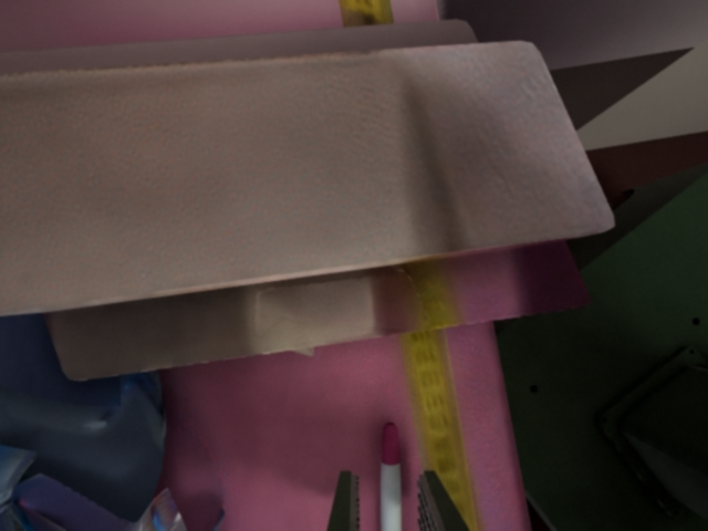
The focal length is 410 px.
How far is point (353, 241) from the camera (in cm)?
13.3
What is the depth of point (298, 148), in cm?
13.5
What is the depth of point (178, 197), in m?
0.13
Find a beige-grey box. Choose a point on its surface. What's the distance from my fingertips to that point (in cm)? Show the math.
Where the fingertips would meet: at (388, 502), depth: about 17.0 cm
Beige-grey box: at (292, 168), depth: about 13.5 cm
Forward = object depth - fingertip depth = 13.5 - 17.0 = -3.5 cm
Right of the fingertips: about -3.4 cm
Down from the fingertips: about -12.9 cm
Total distance = sqrt(forward^2 + right^2 + down^2) = sqrt((-3.5)^2 + (-3.4)^2 + (-12.9)^2) = 13.8 cm
